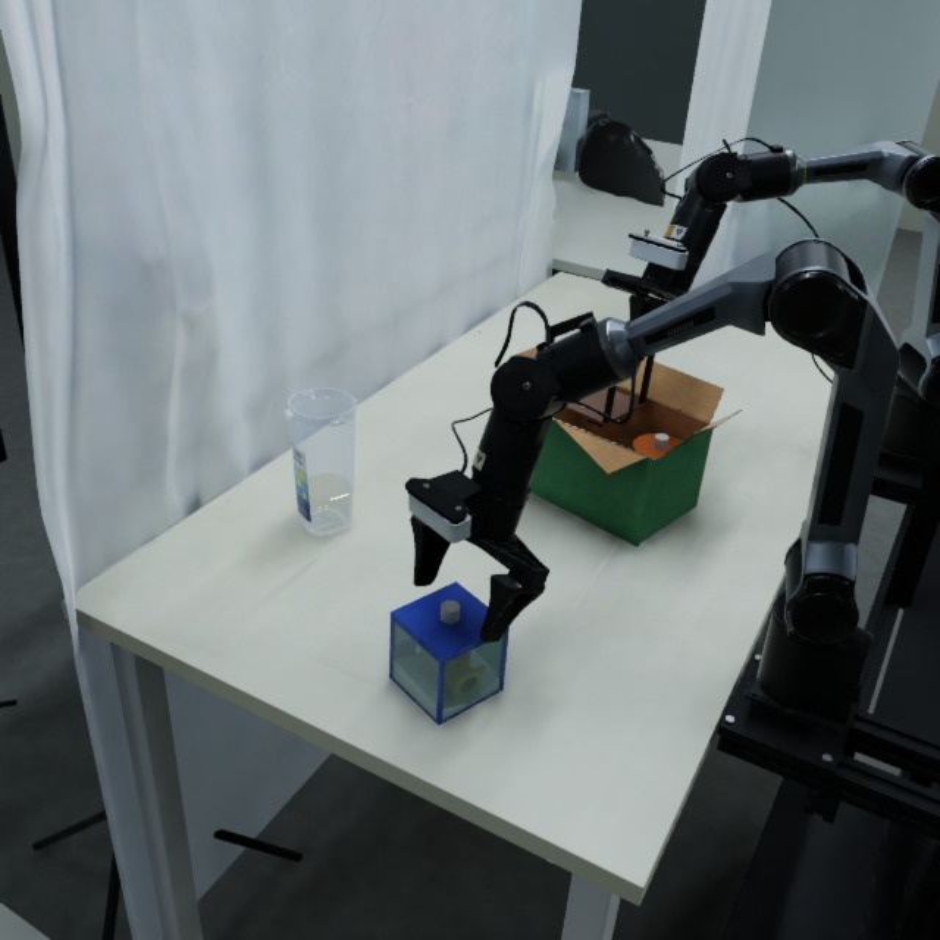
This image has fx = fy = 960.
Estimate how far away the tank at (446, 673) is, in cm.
97.7
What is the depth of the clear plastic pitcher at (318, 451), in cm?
119.5
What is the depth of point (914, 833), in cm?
148.3
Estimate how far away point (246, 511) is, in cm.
123.9
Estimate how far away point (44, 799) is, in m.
1.740
